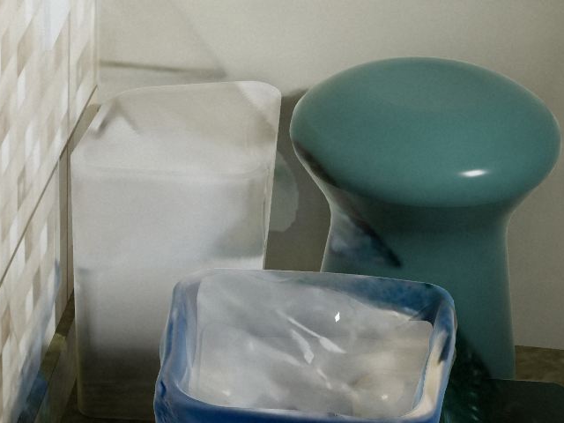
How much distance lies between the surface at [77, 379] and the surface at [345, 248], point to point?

0.27 m

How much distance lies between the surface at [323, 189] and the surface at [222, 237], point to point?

0.10 m

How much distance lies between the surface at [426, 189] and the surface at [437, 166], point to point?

0.02 m

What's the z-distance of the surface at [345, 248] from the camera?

2.19 m

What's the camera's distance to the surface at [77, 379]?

2.27 m

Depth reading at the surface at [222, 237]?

2.18 m

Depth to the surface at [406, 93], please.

2.15 m

